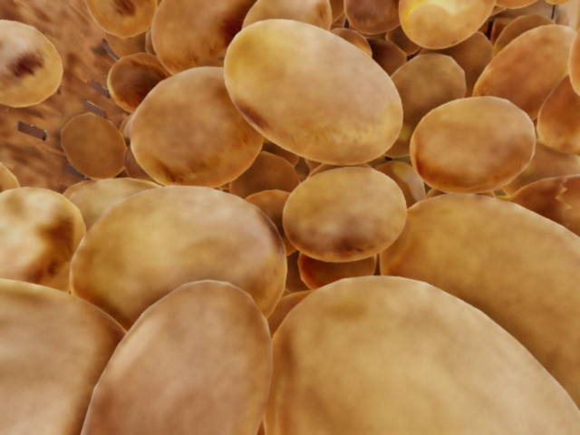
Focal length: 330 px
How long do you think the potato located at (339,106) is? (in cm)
8
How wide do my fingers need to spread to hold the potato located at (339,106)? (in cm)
5
